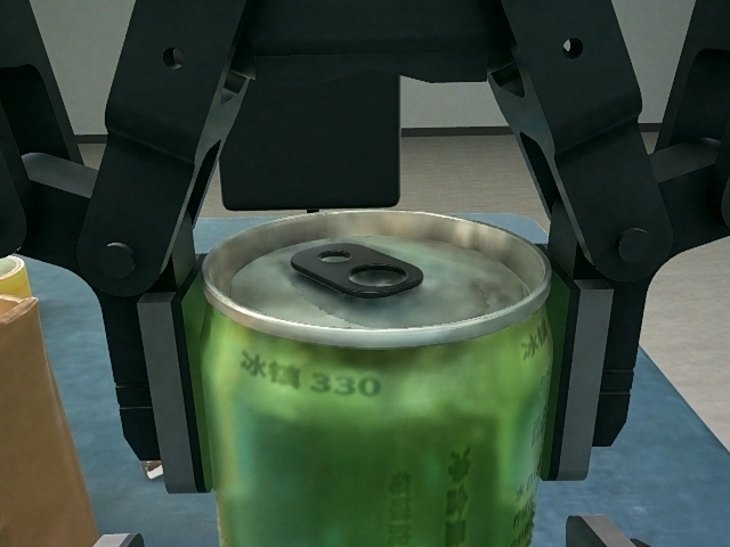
**Question:** Looking at this photo, is the surface at (299, 169) or the surface at (204, 180) farther from where the picture was taken? Answer in JSON.
**Answer:** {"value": "surface at (299, 169)"}

**Question:** camera to the surface at (434, 422) distance pls
Answer in centimeters. Answer in JSON.
**Answer:** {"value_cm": 8.6}

**Question:** What is the depth value of the surface at (220, 332) (centimeters)? Answer in JSON.
**Answer:** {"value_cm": 9.6}

**Question:** How much farther off is the surface at (8, 484) than the surface at (144, 172) (centimeters)? Answer in JSON.
**Answer:** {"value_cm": 14.5}

**Question:** Camera distance of the surface at (727, 438) (centimeters)? Answer in JSON.
**Answer:** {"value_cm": 167.3}

**Question:** Checking: how far is the surface at (434, 422) from the surface at (299, 169) (centimeters)? Answer in JSON.
**Answer:** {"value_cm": 152.5}

